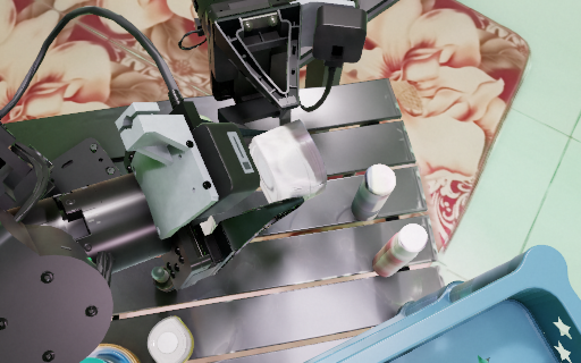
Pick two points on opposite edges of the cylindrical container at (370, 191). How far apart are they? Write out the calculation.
Actual size ≈ 3.2 cm
Edges: (359, 186), (386, 199)
Size in pixels = sqrt((386 - 359)^2 + (199 - 186)^2) = 30 px
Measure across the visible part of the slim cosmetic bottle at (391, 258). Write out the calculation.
Actual size ≈ 2.8 cm
Edges: (382, 248), (400, 268)
Size in pixels = sqrt((400 - 382)^2 + (268 - 248)^2) = 27 px
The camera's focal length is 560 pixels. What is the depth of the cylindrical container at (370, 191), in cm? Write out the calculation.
Depth = focal length * actual size / size in pixels = 560 * 3.2 / 30 = 59.7 cm
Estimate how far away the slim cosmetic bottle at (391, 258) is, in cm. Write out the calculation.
Depth = focal length * actual size / size in pixels = 560 * 2.8 / 27 = 58.1 cm
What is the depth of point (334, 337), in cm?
112.3
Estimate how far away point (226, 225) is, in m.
0.347
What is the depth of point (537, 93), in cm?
132.6
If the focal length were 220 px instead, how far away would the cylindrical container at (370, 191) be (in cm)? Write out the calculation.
Depth = focal length * actual size / size in pixels = 220 * 3.2 / 30 = 23.5 cm
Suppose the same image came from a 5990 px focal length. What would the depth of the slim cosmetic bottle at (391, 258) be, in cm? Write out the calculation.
Depth = focal length * actual size / size in pixels = 5990 * 2.8 / 27 = 621.2 cm
